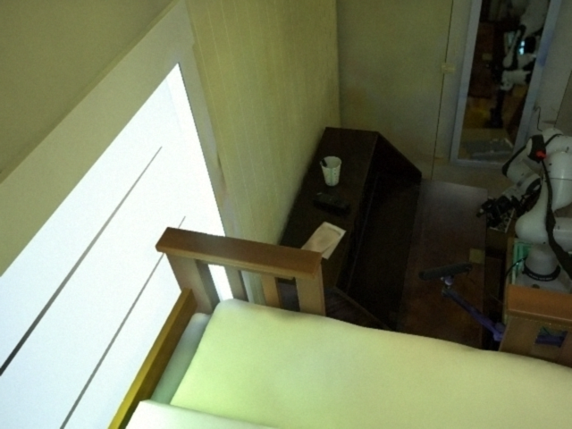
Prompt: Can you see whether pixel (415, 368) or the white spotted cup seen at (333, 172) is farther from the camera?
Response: The white spotted cup seen at (333, 172)

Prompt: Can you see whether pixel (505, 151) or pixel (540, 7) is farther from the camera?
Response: Pixel (505, 151)

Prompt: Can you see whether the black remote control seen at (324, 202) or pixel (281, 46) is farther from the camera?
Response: The black remote control seen at (324, 202)

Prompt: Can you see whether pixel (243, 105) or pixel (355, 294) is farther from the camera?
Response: Pixel (355, 294)

